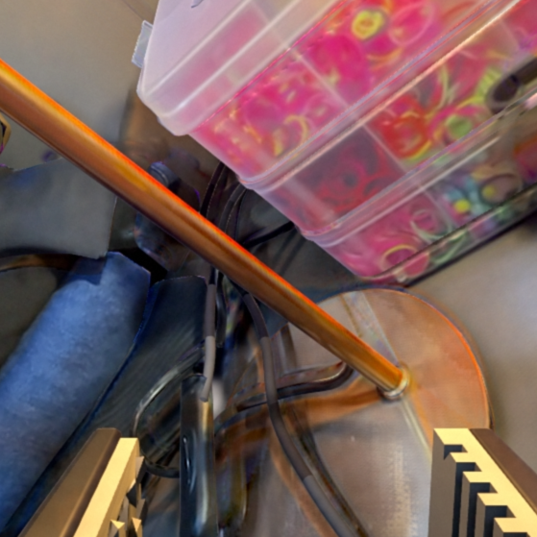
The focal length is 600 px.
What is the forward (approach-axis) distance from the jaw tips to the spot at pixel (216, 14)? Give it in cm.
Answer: 15.0 cm
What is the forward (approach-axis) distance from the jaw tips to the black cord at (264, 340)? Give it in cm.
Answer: 20.4 cm
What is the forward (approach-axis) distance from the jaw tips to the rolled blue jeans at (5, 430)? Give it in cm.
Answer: 20.4 cm
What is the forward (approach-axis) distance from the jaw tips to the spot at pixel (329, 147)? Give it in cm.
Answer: 16.8 cm
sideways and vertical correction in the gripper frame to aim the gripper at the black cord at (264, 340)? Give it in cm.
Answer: right: 0.1 cm and down: 4.0 cm
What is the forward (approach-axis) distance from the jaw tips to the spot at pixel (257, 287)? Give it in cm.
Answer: 12.1 cm
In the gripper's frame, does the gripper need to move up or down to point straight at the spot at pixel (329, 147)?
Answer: up
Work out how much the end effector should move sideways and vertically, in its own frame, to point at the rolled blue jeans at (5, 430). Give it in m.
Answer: left: 0.125 m and down: 0.086 m
